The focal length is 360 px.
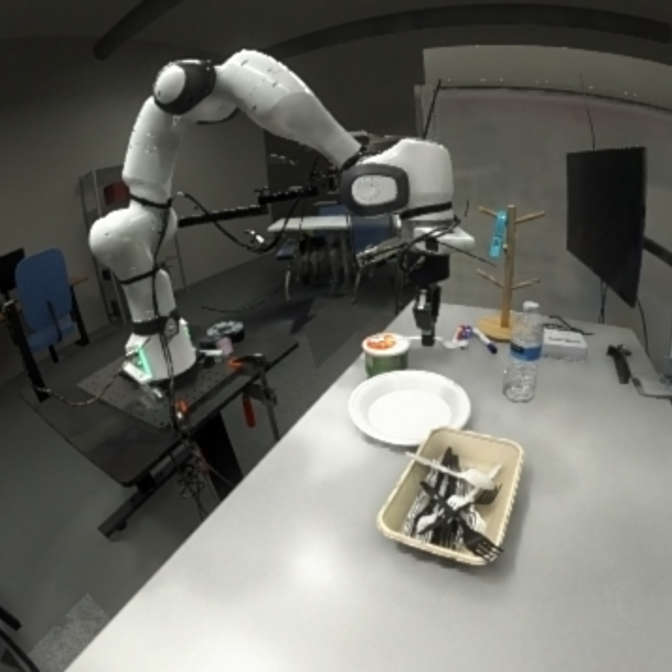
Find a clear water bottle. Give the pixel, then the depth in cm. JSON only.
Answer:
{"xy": [522, 390], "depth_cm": 61.4}

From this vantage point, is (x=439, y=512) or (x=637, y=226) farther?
(x=637, y=226)

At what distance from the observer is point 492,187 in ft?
4.619

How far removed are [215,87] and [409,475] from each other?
0.698 m

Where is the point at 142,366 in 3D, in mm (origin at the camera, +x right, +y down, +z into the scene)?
(-465, 67, 781)

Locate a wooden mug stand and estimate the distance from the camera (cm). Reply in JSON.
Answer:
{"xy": [494, 326], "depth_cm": 94.0}

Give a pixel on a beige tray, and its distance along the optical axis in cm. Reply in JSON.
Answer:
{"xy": [486, 447], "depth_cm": 49.9}

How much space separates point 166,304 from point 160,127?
38.0 cm

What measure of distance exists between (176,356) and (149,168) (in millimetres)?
419

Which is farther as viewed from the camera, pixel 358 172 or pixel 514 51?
pixel 514 51

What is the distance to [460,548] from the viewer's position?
0.376 m

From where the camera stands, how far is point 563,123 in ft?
3.699

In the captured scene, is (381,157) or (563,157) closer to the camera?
(381,157)

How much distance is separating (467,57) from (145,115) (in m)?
1.386

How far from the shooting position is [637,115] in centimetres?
93.4

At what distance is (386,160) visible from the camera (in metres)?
0.509

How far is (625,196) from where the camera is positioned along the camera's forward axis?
599 mm

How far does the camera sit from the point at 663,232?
3.501 feet

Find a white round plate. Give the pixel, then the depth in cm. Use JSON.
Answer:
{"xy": [415, 396], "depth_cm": 70.2}

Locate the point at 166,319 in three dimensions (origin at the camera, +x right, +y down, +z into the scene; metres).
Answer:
(-0.381, -0.040, 0.755)

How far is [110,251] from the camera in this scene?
0.600 metres

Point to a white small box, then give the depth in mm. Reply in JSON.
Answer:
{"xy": [573, 341], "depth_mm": 771}
